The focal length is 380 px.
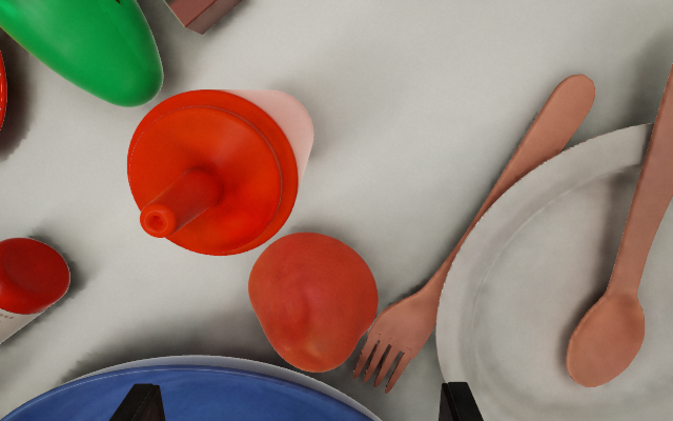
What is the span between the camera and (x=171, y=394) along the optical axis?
19.9cm

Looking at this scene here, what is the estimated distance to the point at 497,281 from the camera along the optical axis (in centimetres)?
18.5

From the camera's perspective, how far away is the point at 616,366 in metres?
0.194

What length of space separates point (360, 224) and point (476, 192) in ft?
0.180

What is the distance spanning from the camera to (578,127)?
16.6 cm

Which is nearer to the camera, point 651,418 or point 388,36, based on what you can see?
point 388,36

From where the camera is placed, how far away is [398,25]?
0.499ft

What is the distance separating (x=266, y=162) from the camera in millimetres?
74

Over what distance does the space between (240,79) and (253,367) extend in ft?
0.394

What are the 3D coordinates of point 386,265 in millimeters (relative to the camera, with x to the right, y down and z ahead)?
(24, 27, 184)

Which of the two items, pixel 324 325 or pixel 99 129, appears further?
pixel 99 129

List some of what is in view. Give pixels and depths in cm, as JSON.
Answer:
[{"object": "pink utensil", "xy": [615, 340], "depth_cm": 19.2}, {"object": "reddish fruit", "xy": [313, 317], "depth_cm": 13.4}, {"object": "red squeeze bottle", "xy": [218, 140], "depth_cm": 7.2}]

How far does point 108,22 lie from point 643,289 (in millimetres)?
252

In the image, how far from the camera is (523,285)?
0.609ft

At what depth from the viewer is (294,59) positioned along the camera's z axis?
15.5 cm

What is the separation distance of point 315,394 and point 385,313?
0.049 m

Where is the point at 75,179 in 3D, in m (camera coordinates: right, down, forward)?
(-0.115, -0.014, 0.169)

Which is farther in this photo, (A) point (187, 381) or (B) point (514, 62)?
(A) point (187, 381)
